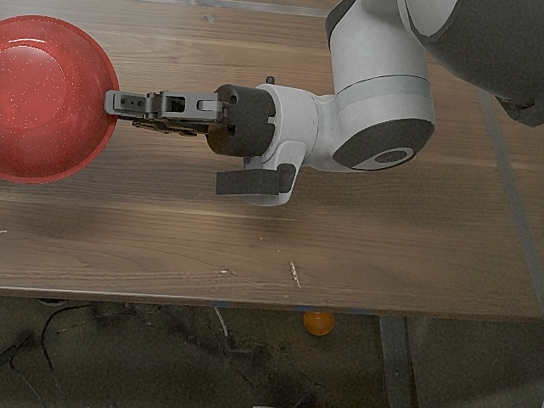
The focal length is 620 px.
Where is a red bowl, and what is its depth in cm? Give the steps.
Position in the image: (41, 83)
Edges: (26, 183), (36, 15)
Span in the image = sqrt((36 - 26)^2 + (183 - 15)^2) = 168 px
Physical span ≈ 16.0 cm
Depth = focal length * physical span / span in the image = 620 * 16.0 / 168 = 59.0 cm
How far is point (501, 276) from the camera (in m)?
0.782
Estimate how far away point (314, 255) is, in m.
0.760
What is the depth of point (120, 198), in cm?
76.3
